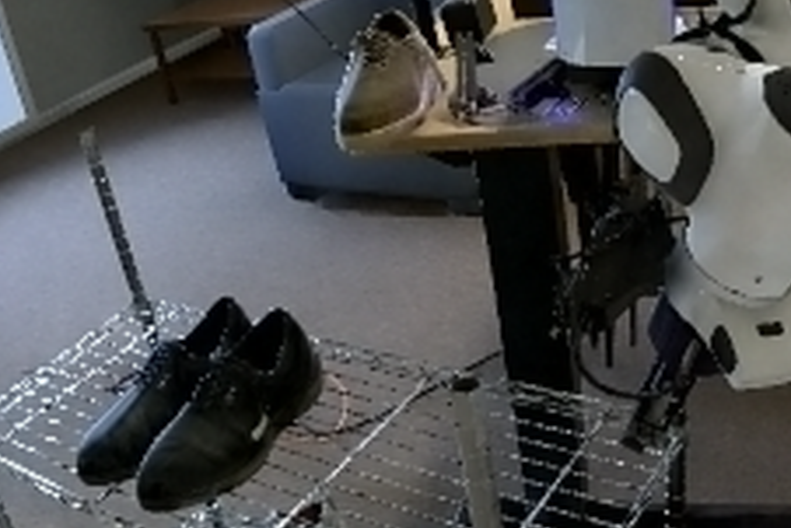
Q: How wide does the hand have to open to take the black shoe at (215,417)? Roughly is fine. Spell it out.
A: Eleven centimetres.
